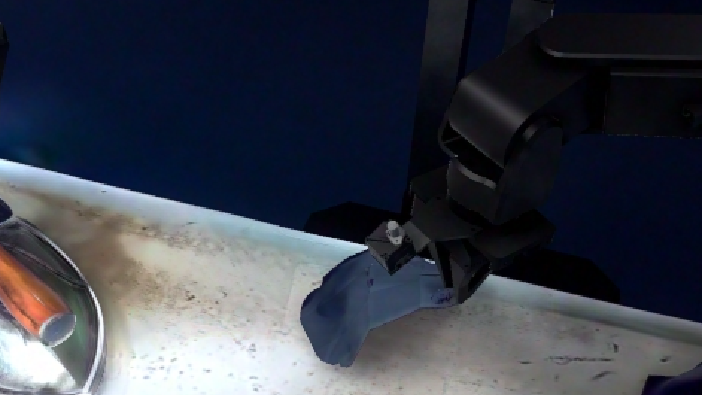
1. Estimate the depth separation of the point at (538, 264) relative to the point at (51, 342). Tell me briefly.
Around 902 mm, I think.
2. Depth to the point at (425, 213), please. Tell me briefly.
Roughly 631 mm from the viewpoint.
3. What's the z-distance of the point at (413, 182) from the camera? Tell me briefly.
It's about 663 mm away.
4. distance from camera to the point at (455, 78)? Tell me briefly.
The depth is 1053 mm.
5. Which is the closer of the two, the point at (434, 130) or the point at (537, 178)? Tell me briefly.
The point at (537, 178) is closest.
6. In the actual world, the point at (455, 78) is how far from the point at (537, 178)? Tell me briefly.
Straight line: 475 mm.
